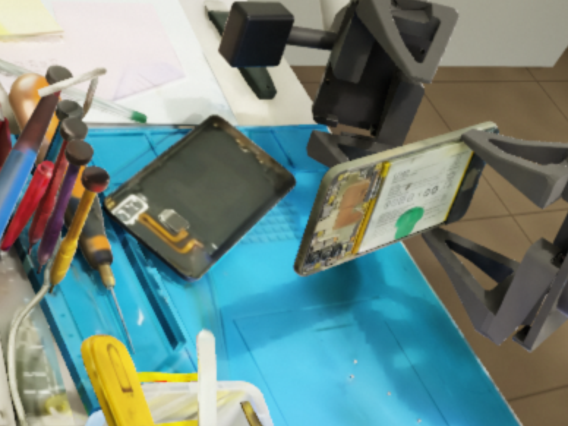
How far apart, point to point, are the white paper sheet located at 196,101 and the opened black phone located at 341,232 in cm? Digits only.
29.3
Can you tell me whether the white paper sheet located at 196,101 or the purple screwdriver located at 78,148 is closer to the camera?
purple screwdriver
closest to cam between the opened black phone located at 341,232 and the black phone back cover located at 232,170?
opened black phone
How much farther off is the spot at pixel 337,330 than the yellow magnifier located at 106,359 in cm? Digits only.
19.3
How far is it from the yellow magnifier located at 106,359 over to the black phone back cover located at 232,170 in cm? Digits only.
28.4
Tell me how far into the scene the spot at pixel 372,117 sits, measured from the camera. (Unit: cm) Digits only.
85.3
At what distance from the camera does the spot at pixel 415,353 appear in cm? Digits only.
82.8
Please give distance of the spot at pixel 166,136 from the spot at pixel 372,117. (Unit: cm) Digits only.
15.5
